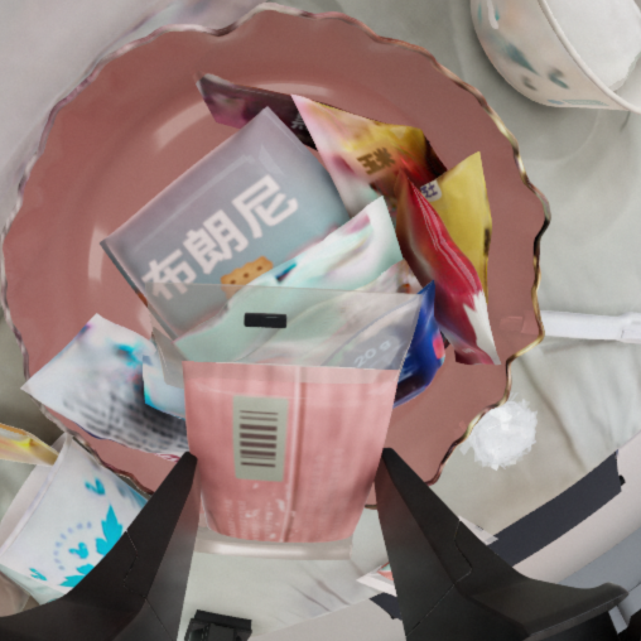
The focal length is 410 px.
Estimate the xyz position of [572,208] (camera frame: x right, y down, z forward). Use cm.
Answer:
(15.5, -6.6, 21.4)

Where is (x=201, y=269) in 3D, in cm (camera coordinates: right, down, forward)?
(-4.8, -2.1, 16.1)

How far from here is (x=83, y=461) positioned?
8.45 inches

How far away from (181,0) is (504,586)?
0.648ft

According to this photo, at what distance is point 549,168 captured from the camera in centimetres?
20.7

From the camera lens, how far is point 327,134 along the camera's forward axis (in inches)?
6.30

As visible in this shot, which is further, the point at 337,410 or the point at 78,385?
the point at 78,385

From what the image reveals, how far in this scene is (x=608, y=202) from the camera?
21.4 centimetres

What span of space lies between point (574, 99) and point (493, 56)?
1.94 inches

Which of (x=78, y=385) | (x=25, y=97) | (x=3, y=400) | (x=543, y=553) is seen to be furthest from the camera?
(x=543, y=553)

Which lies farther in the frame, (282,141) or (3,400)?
(3,400)

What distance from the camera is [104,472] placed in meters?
0.227

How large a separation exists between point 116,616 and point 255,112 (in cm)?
17.8

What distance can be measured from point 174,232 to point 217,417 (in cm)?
8.6

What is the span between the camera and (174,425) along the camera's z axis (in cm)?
16.6

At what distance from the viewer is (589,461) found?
0.294m

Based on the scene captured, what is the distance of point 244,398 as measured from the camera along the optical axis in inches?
3.80
